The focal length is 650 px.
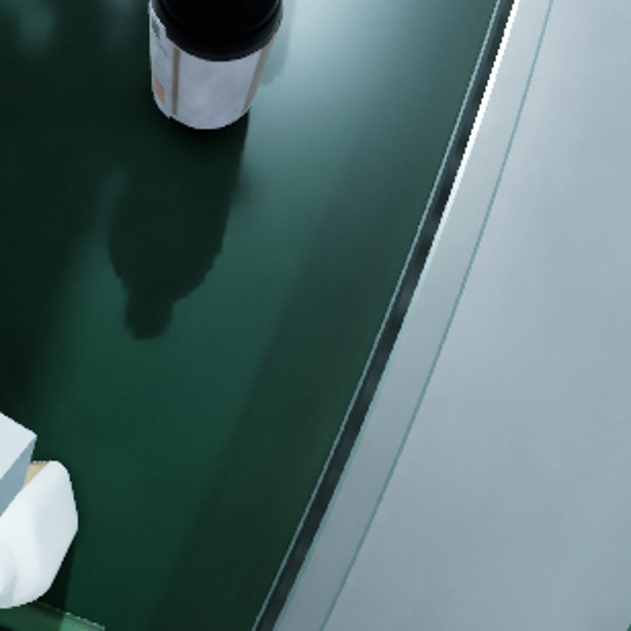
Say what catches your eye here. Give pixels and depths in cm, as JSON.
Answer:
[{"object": "black bottle", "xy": [224, 70], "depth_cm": 33.1}, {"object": "green belt cleat", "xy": [70, 629], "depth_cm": 40.0}]

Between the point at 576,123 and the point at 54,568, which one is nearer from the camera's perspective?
the point at 54,568

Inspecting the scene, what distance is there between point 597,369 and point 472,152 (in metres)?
0.204

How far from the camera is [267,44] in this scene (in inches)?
12.81

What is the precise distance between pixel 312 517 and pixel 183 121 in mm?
290

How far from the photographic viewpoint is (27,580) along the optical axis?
0.284m

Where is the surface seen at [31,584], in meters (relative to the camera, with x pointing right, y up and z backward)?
(-0.140, -0.138, -0.286)

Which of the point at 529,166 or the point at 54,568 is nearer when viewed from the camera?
the point at 54,568

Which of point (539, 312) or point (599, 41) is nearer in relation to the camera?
point (539, 312)

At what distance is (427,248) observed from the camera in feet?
1.517

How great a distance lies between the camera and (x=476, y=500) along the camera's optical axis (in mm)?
466

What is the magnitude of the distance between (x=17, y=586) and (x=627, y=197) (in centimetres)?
53.3

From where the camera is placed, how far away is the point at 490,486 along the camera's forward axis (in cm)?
46.9

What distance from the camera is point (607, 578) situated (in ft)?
1.616

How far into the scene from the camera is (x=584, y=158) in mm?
504

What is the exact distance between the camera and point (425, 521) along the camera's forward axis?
455mm

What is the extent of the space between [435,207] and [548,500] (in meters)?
0.248

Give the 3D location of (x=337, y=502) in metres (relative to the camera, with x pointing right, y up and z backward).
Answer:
(0.015, -0.128, -0.430)
